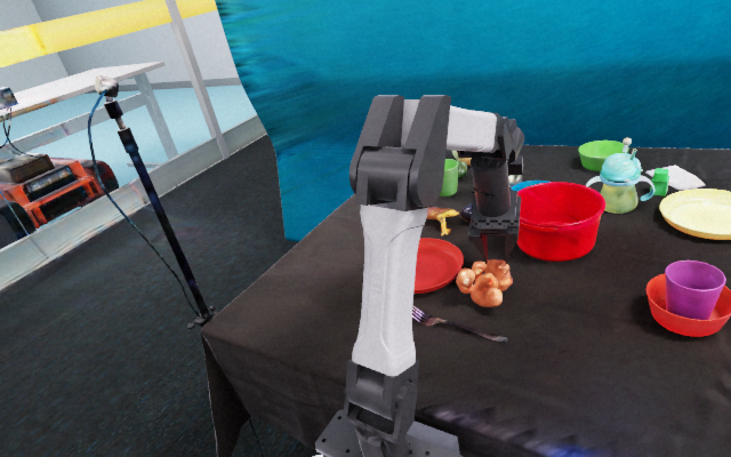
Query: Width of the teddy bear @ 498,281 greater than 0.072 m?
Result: Yes
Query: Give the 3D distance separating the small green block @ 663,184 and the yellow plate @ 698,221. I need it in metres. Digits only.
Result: 0.126
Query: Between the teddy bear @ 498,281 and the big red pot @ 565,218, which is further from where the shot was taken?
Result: big red pot
